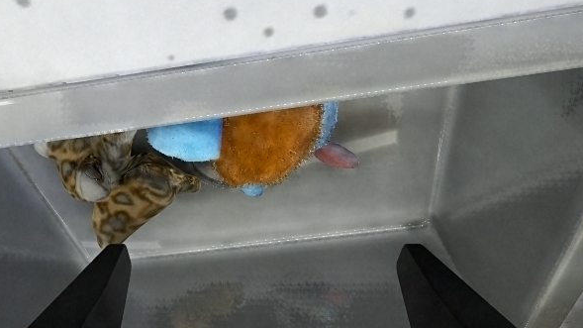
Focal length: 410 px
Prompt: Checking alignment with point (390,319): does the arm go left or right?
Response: right

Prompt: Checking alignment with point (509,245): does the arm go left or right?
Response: right

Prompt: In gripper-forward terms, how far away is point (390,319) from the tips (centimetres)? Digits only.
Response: 4.0

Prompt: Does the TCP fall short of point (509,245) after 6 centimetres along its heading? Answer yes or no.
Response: No

